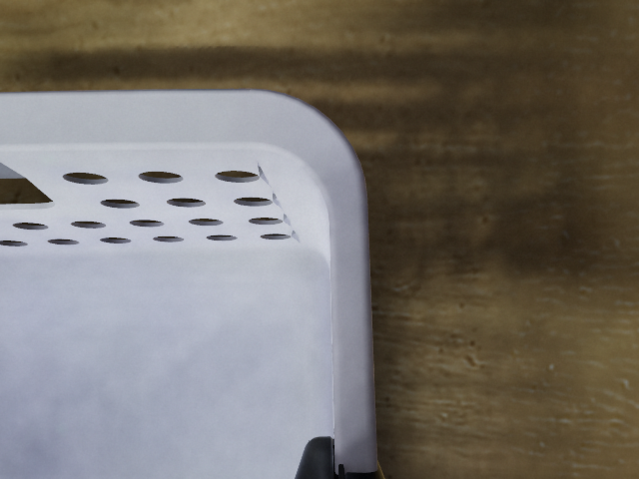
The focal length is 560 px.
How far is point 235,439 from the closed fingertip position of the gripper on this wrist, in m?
0.075

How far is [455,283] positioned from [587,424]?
59 millimetres

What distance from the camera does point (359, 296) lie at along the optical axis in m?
0.086

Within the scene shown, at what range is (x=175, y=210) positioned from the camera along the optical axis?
0.419ft

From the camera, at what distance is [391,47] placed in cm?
19.9

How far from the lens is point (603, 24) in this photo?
189mm

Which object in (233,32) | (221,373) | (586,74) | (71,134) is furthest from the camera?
(233,32)

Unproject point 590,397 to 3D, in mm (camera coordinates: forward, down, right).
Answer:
(176, 50, 86)

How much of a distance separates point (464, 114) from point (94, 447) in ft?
0.517

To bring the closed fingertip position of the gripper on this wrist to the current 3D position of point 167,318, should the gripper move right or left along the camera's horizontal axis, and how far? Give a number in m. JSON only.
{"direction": "left", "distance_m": 0.049}

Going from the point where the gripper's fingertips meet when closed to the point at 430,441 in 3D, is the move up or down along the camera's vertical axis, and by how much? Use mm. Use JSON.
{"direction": "down", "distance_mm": 27}

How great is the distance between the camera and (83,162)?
0.328 ft

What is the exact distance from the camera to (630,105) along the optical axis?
0.606ft

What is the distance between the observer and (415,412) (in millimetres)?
183

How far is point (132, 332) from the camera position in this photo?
0.171 metres

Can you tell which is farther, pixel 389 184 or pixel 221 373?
pixel 389 184

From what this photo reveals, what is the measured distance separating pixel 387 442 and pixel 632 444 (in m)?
0.076

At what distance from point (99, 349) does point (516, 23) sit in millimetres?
174

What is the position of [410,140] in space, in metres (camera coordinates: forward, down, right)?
(0.194, -0.034, 0.032)

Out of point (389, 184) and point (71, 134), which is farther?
point (389, 184)

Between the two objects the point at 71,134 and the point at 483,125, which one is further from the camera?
the point at 483,125

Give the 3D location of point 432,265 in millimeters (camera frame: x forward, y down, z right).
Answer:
(188, 9, 38)

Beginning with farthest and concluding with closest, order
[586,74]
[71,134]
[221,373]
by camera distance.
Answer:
1. [586,74]
2. [221,373]
3. [71,134]

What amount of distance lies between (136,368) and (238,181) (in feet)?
0.285

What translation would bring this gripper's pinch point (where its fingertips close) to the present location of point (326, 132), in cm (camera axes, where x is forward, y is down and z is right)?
(-0.5, -5.6, -0.2)

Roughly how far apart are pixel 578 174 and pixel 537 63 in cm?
4.1

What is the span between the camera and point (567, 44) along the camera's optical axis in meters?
0.190
